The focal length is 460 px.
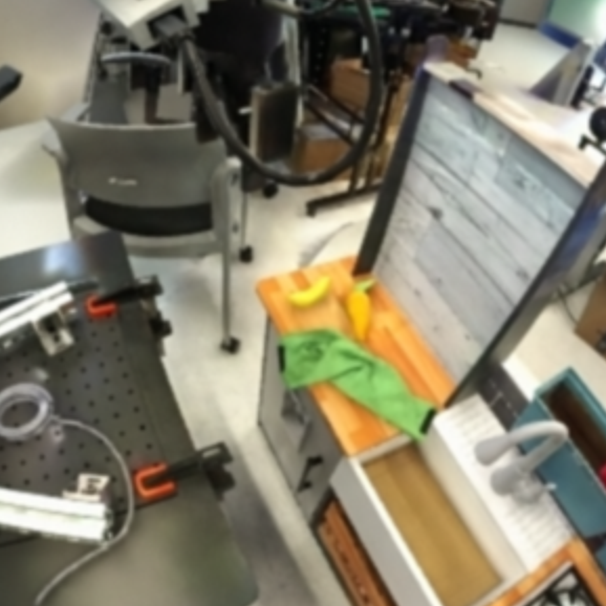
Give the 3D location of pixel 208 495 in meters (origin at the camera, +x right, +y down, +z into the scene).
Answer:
(-0.102, 0.215, 0.473)

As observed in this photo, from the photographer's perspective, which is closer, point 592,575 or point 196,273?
point 592,575

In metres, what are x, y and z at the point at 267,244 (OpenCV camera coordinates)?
(-0.143, -0.235, 1.829)

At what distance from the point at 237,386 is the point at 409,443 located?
27.58 inches

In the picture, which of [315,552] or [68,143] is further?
[315,552]

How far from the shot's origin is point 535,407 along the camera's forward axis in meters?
0.619

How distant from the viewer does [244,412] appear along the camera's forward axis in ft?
4.408

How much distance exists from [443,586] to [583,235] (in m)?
0.579

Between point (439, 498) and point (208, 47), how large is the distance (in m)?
0.785

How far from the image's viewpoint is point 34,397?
48.5cm

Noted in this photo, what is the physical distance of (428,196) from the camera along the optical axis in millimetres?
744

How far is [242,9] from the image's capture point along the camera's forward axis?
0.251 m

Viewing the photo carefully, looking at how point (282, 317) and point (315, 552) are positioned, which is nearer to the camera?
point (282, 317)

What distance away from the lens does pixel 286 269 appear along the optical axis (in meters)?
1.750

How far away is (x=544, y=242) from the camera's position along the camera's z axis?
0.549 metres

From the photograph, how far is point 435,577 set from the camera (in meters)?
0.650

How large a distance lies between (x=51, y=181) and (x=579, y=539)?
236.2 cm
